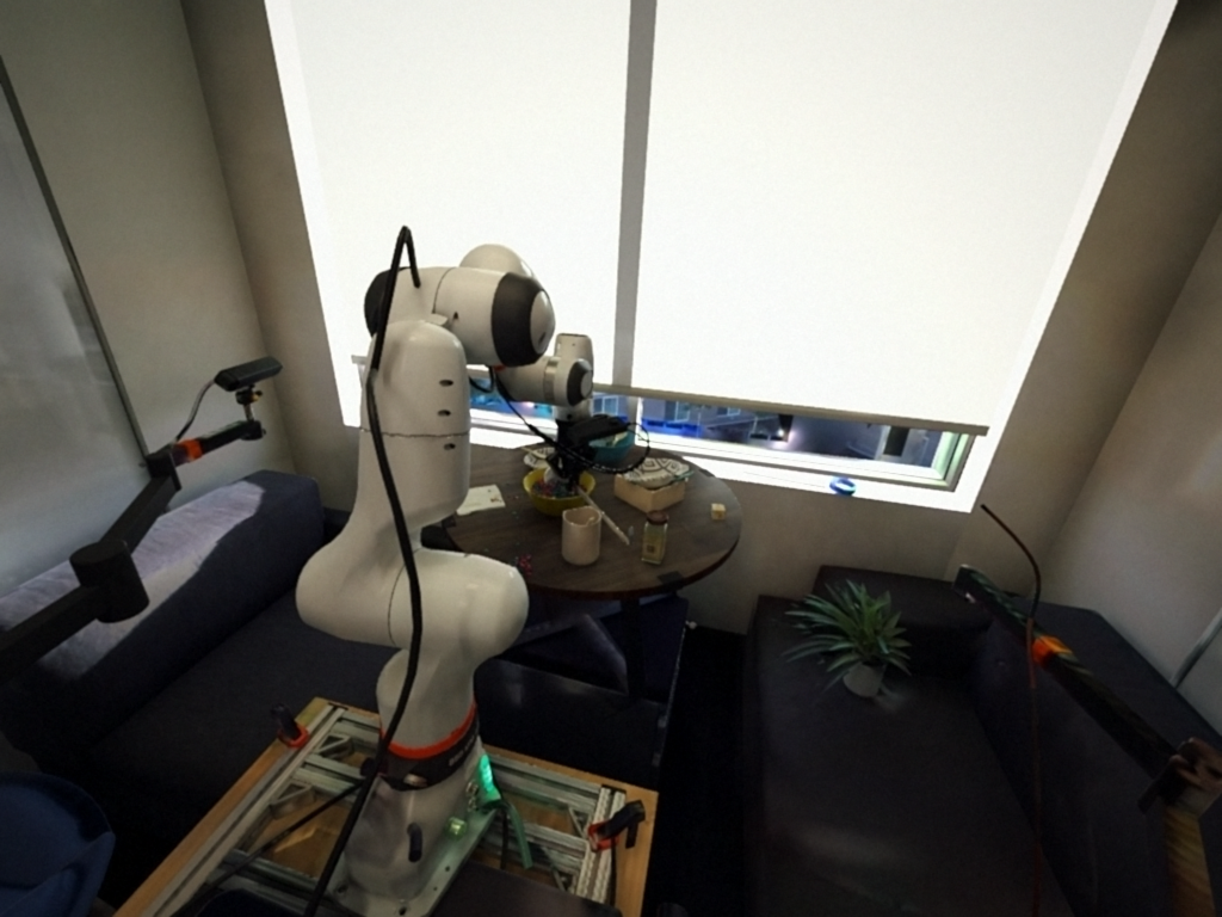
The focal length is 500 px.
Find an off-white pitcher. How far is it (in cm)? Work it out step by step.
Position in the image: (585, 553)
Edge pixels: (579, 565), (582, 507)
Apparent span = √((582 − 579)² + (565 − 507)²) = 58 px
Real span ≈ 12.3 cm
Distance from the camera = focal length × real span / apparent span = 500 × 12.3 / 58 = 106.0 cm
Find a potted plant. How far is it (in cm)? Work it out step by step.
Position in the image: (869, 666)
Edge pixels: (845, 684), (850, 580)
Apparent span = √((850 − 845)² + (684 − 580)²) = 104 px
Real span ≈ 33.4 cm
Distance from the camera = focal length × real span / apparent span = 500 × 33.4 / 104 = 160.6 cm
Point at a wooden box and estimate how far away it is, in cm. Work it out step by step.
Position in the image: (655, 499)
Edge pixels: (614, 491), (683, 496)
Apparent span = √((683 − 614)² + (496 − 491)²) = 69 px
Real span ≈ 18.3 cm
Distance from the camera = focal length × real span / apparent span = 500 × 18.3 / 69 = 132.6 cm
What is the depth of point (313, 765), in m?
0.74
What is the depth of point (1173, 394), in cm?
136.7
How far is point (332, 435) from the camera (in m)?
2.26
